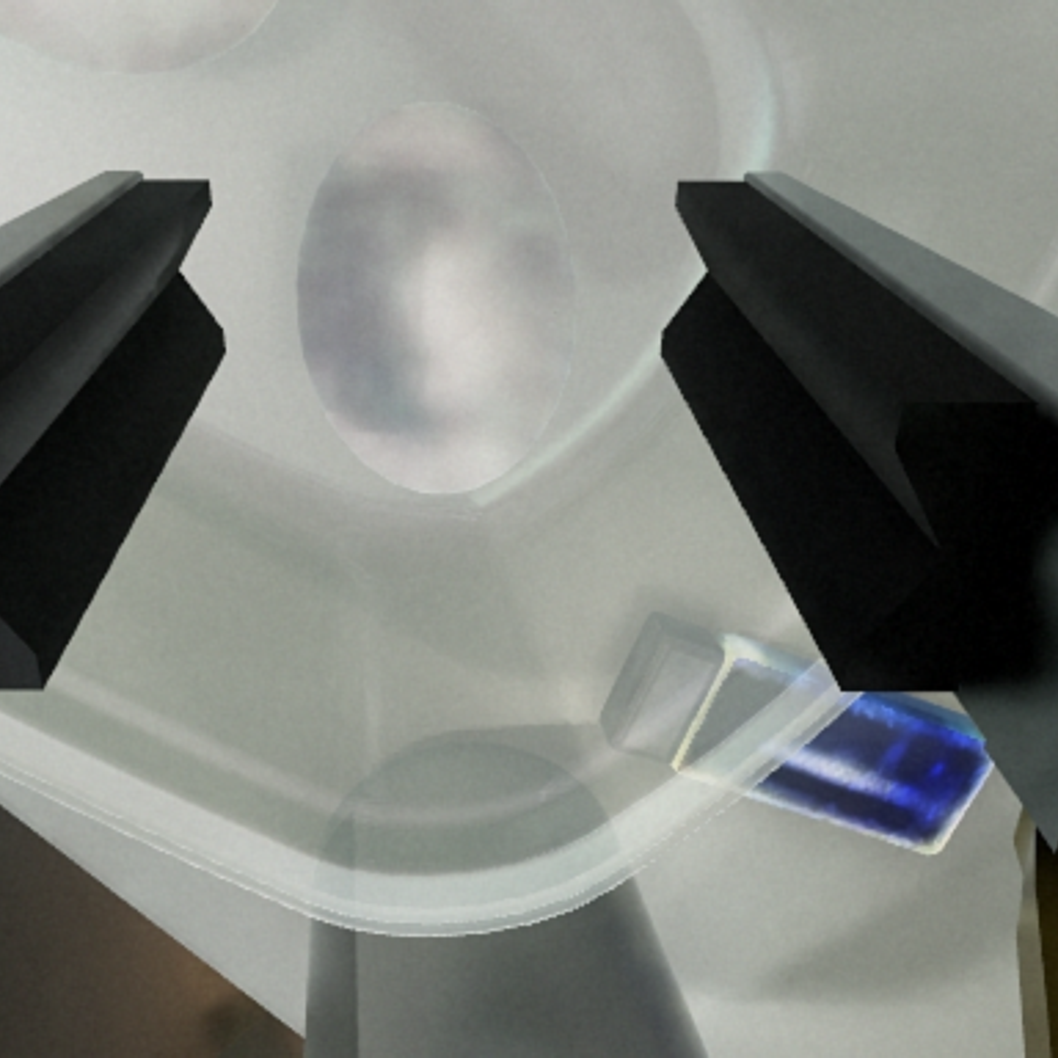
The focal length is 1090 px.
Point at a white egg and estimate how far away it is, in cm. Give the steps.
Position in the image: (428, 384)
Edges: (435, 102), (435, 493)
Apparent size = 493 - 102 = 391 px
Physical size ≈ 5.4 cm
Depth = focal length · physical size / apparent size = 1090 · 5.4 / 391 = 15.1 cm
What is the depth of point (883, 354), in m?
0.07
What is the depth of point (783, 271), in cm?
8.6
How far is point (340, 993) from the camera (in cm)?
16.3
